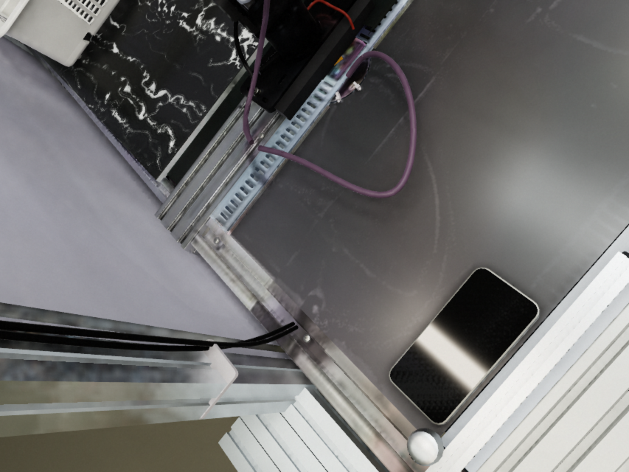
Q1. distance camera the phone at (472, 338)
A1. 449 mm

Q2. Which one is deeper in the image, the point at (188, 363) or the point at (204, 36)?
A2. the point at (204, 36)

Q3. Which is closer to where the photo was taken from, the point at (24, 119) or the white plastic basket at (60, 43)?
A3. the point at (24, 119)

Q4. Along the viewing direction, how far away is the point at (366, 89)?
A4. 592 mm

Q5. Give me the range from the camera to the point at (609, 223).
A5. 434 mm

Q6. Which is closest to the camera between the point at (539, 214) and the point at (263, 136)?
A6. the point at (539, 214)

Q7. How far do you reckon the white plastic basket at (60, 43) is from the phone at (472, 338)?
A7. 848 mm

